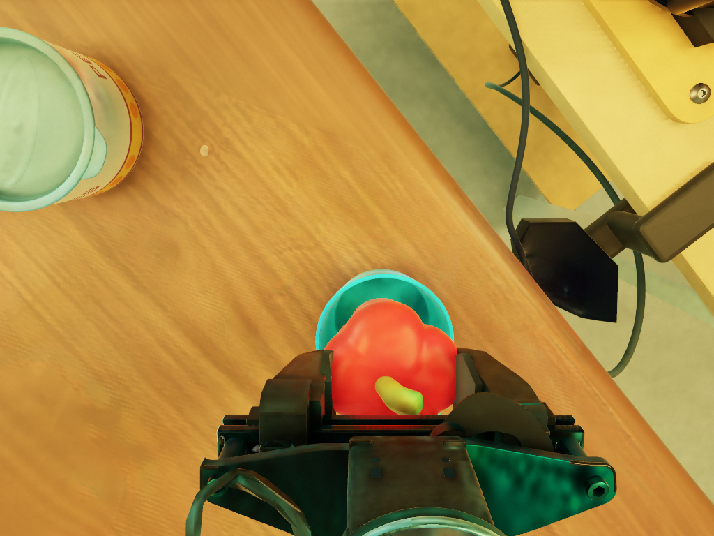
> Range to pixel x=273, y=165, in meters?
0.267 m
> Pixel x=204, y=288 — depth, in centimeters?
27.8 cm
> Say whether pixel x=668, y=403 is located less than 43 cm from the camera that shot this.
no
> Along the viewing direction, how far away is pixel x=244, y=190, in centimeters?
26.9 cm
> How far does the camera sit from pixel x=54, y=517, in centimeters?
30.3 cm
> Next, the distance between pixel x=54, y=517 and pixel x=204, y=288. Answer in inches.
5.7 in
